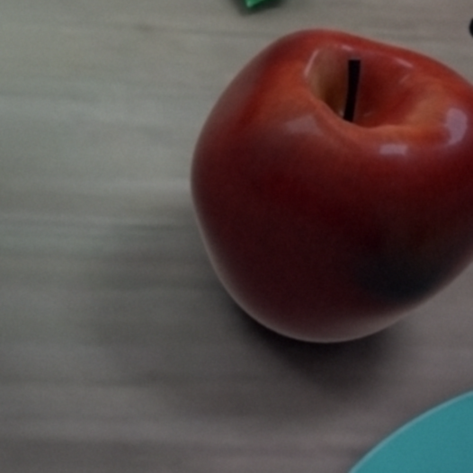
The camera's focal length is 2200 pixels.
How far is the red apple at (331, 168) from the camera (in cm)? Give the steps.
Real size ~ 7.6 cm
Edges: (331, 29), (331, 341)
Size in pixels = 341 - 29 = 312 px
Depth = focal length * real size / size in pixels = 2200 * 7.6 / 312 = 53.6 cm
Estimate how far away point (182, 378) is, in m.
0.539
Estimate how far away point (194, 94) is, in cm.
61.9
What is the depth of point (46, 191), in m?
0.580
